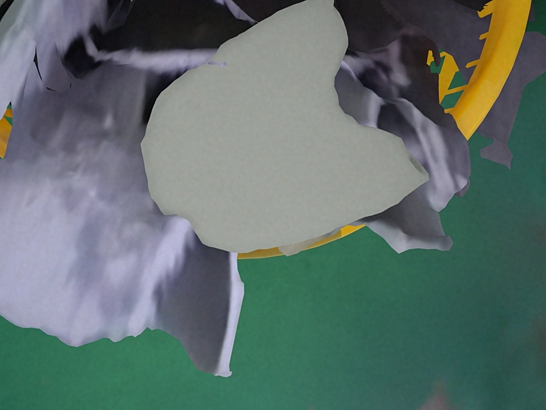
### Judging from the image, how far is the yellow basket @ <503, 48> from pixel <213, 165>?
233 mm

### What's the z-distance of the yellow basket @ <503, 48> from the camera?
479 mm

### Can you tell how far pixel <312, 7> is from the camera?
428 mm

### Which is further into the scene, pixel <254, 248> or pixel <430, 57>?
pixel <430, 57>

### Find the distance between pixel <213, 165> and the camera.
416 mm

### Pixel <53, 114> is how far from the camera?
434 mm

